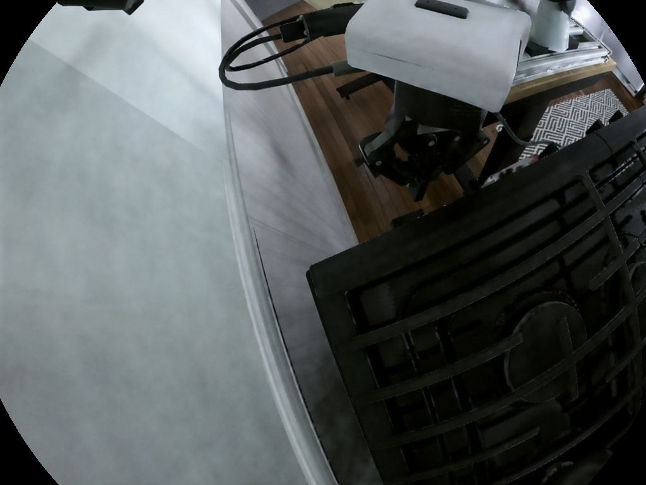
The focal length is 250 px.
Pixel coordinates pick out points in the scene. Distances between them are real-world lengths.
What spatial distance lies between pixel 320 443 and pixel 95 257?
0.300 metres

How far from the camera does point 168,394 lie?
120 mm

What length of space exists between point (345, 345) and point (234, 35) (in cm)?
106.9

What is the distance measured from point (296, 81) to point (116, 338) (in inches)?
7.33

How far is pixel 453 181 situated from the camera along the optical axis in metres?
1.072

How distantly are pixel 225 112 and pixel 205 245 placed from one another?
0.285m

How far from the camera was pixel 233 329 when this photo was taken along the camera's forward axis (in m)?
0.214

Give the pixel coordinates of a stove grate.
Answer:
(425, 242)

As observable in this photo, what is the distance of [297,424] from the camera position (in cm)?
21.7

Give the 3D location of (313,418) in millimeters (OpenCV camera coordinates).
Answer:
(-12, 219, 254)

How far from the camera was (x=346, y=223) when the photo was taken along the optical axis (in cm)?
104.9

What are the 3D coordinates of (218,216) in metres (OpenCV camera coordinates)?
(-0.120, -0.030, 0.266)

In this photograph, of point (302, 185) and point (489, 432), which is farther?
point (302, 185)

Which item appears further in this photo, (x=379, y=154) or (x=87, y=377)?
(x=379, y=154)

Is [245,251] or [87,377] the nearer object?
[87,377]

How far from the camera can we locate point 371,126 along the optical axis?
4.227 feet

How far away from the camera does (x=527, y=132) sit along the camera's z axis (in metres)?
0.429

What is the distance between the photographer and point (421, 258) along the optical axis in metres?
0.190
